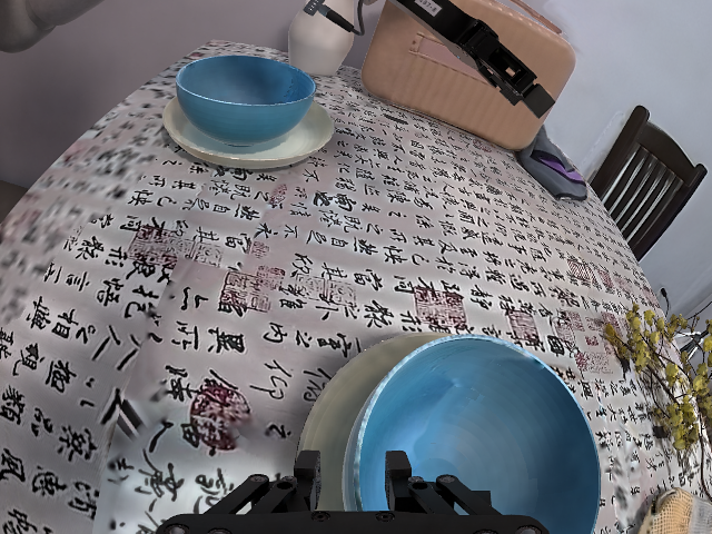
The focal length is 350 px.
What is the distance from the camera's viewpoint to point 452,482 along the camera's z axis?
9.4 cm

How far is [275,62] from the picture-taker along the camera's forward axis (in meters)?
0.368

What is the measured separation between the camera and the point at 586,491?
5.63 inches

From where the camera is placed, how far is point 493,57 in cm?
19.3

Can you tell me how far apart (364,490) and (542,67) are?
60.0 centimetres

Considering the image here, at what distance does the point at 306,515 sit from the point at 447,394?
15.5cm

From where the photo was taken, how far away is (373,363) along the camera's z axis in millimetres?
220

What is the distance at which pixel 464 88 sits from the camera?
499 millimetres

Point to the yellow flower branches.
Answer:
(679,432)

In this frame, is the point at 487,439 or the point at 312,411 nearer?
the point at 312,411

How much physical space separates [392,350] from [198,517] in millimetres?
175

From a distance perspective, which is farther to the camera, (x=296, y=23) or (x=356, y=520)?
(x=296, y=23)

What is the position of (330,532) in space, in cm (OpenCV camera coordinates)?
(-0.6, 6.1, 6.5)

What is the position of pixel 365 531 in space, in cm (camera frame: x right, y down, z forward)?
(0.2, 6.1, 6.5)

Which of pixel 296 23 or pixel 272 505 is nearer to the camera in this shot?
pixel 272 505

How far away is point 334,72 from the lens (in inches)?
22.78

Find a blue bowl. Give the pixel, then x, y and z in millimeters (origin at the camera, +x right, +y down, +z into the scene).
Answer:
(225, 104), at (-113, -141, 267)

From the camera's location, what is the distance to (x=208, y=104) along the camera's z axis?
267mm

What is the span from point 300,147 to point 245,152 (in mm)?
66
